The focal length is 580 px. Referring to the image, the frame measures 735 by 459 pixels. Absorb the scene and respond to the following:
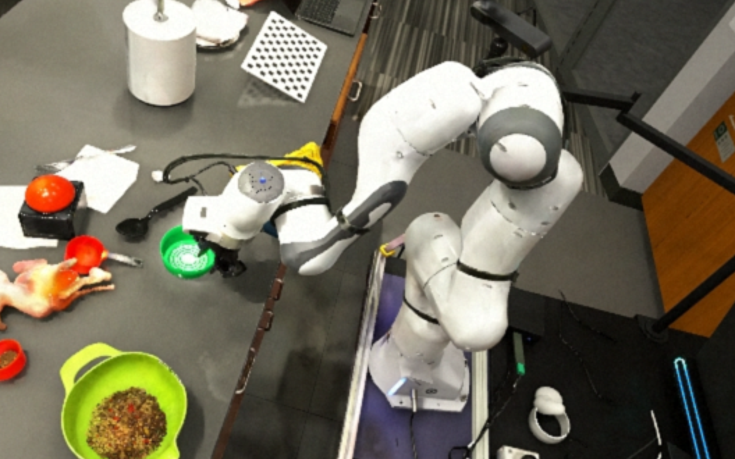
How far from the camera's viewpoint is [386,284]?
4.612 ft

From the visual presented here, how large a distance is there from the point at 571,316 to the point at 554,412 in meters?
0.312

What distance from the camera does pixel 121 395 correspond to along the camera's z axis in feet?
3.315

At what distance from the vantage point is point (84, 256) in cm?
115.9

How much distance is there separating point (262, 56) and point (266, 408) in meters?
1.167

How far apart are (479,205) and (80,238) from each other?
0.790m

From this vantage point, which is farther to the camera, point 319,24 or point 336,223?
point 319,24

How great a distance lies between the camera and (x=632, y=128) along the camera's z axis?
1.267 m

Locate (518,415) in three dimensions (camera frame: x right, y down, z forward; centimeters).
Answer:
(32.2, 39.6, 130.3)

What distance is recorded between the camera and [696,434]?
129.6 centimetres

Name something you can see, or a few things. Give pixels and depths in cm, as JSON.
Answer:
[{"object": "white napkin", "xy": [105, 174], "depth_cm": 130.5}, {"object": "toy", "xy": [38, 298], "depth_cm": 104.7}, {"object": "laptop", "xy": [340, 14], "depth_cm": 192.5}, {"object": "white paper towel roll", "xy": [159, 84], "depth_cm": 141.1}, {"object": "lime green mixing bowl", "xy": [135, 370], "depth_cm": 102.3}, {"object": "checkered calibration board", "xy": [299, 54], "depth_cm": 171.4}]

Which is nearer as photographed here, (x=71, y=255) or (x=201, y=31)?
(x=71, y=255)

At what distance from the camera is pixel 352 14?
194.4cm

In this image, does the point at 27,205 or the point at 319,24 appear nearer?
the point at 27,205

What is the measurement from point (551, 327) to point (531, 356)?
11.1cm

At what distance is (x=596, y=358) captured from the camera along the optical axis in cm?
144.3

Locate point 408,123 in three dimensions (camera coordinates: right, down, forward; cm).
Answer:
(5.5, -14.6, 79.0)

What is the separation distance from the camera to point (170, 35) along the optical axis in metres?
1.325
